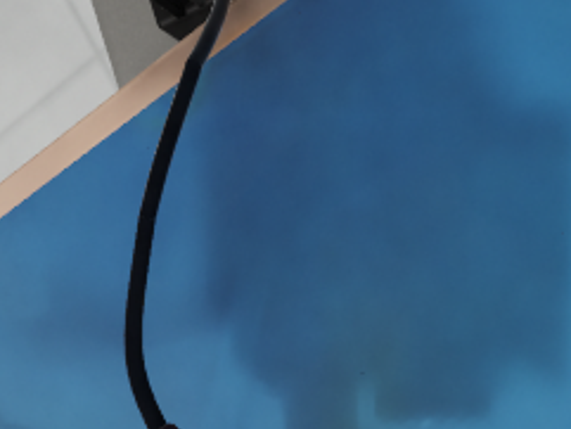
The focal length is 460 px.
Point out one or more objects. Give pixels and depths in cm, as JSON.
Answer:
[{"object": "black power cord", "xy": [169, 148], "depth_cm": 9.7}]

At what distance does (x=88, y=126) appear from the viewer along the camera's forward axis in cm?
16.8

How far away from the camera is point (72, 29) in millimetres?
1091

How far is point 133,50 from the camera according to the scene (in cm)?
82.1

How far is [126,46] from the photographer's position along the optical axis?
2.707 feet

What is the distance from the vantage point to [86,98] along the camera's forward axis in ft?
3.547

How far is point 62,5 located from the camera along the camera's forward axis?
3.605 feet

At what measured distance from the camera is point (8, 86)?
1.149 meters

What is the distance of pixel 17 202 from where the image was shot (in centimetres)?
17.8
